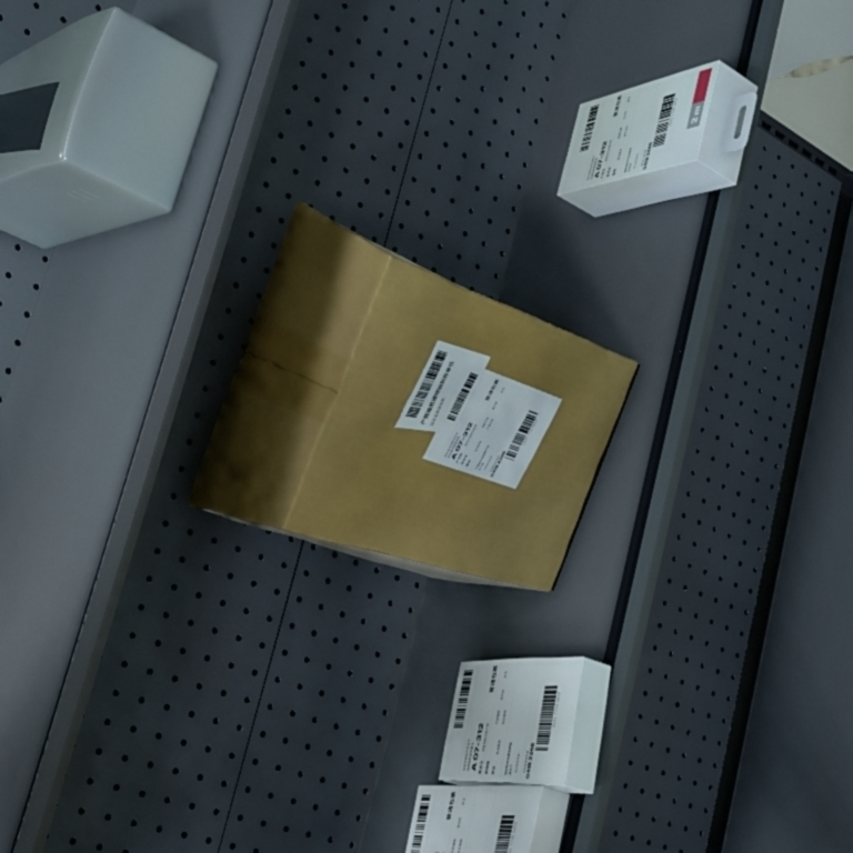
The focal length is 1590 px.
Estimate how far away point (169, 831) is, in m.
1.38
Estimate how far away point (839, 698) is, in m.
1.70
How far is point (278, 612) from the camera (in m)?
1.46
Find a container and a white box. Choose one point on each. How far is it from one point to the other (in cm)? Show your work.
Container: at (133, 102), depth ~ 112.5 cm
White box: at (640, 139), depth ~ 141.7 cm
Offset across the image ~ 39.8 cm
Depth offset = 141.7 - 112.5 = 29.2 cm
Total distance = sqrt(offset across the image**2 + depth offset**2) = sqrt(39.8**2 + 29.2**2) = 49.4 cm
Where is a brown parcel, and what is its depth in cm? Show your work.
Location: (333, 361)
Edge pixels: (243, 353), (595, 481)
Span in the image = sqrt((595 - 243)**2 + (481 - 353)**2) = 375 px
Actual span ~ 32.4 cm
Depth = focal length * actual span / span in the image = 1590 * 32.4 / 375 = 137.4 cm
